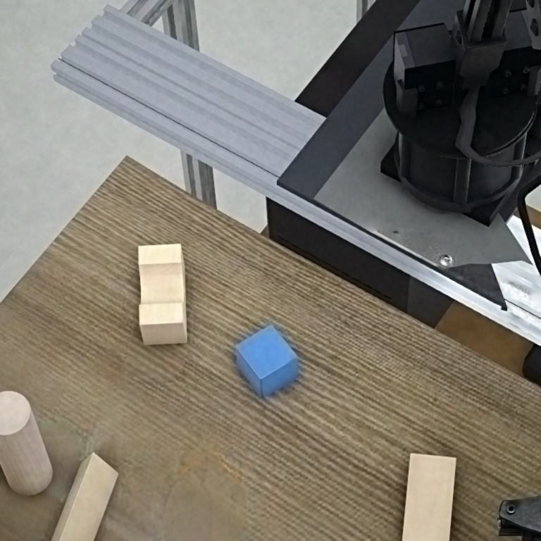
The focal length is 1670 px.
**Question:** Is the wooden triangular prism at pixel (94, 504) less than 53 cm out from the lens?
1. Yes 2. No
**Answer:** 2. No

**Question:** Please tell me the depth of the wooden arch block at pixel (157, 302) as seen from the camera.
1. 501.5 cm 2. 110.5 cm 3. 182.9 cm 4. 302.9 cm
**Answer:** 2. 110.5 cm

**Question:** Could you work out the distance between the blue wooden cube at pixel (264, 370) and the wooden arch block at pixel (157, 302)?
1. 12.8 cm 2. 9.1 cm
**Answer:** 2. 9.1 cm

**Question:** In the actual world, the wooden triangular prism at pixel (94, 504) is how far from the point at (535, 377)?
1. 74.3 cm 2. 53.0 cm
**Answer:** 1. 74.3 cm

**Question:** What's the range from the camera to the point at (388, 529)?
1. 62.8 cm 2. 172.1 cm 3. 104.0 cm 4. 284.7 cm
**Answer:** 3. 104.0 cm

